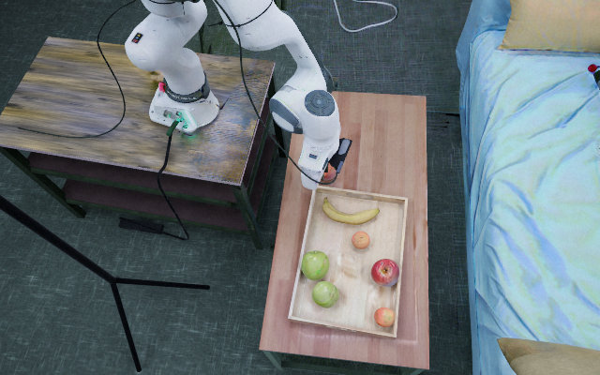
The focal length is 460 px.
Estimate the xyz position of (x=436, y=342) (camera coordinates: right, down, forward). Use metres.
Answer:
(0.499, 0.567, 1.667)

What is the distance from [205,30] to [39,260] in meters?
1.43

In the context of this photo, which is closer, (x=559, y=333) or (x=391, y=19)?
(x=559, y=333)

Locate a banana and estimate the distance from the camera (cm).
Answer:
(359, 219), 135.3 cm

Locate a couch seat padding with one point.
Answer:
(549,233)

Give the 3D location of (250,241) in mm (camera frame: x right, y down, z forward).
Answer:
(-205, 224, 1897)

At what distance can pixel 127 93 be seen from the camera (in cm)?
153.8

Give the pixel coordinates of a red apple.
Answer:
[384, 269]

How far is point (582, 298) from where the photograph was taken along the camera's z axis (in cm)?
125.6

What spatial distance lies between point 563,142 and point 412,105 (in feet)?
1.64

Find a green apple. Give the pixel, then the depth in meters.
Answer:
[315,264], 1.246 meters

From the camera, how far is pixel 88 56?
162.2 centimetres

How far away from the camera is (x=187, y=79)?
1277mm

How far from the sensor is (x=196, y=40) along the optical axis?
2468mm

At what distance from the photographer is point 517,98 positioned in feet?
5.20

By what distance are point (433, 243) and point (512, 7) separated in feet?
2.98

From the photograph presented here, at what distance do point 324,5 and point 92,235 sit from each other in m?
1.70

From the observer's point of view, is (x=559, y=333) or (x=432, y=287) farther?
(x=432, y=287)

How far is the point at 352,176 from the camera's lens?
1.46 metres

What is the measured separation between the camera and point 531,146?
4.896 ft
